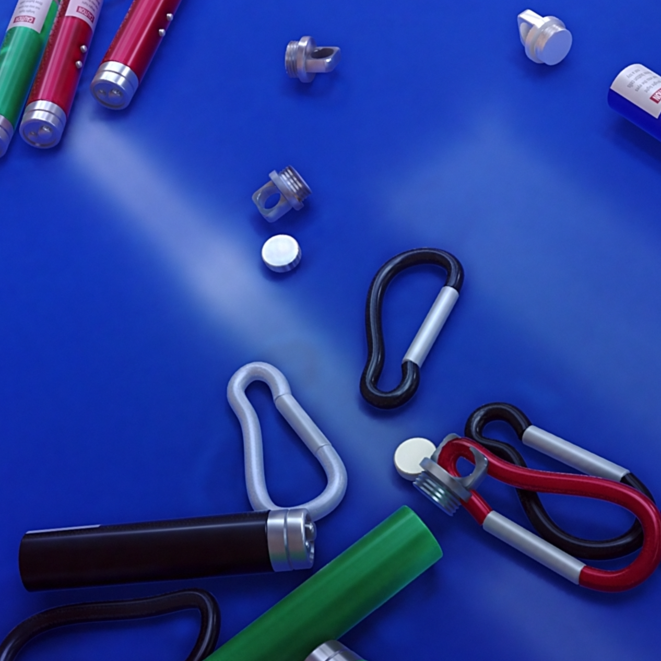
point-to-point distance the black carabiner located at [378, 399]–the green tube located at [311, 610] (cm):
5.7
the red cylinder located at [61, 78] depth from viewpoint (cm):
38.0
the green tube located at [311, 610] observed depth (cm):
24.8
depth reading for the black carabiner located at [378, 399] (cm):
28.8
camera range to the white carabiner located at [288, 413] (cm):
29.1
estimated depth of the black laser pointer located at [200, 555] (cm):
26.5
the white carabiner located at [288, 413]–the spot at pixel [7, 36] distance (cm):
17.6
the black laser pointer located at [200, 555]–the spot at pixel [98, 81] distance (cm):
16.6
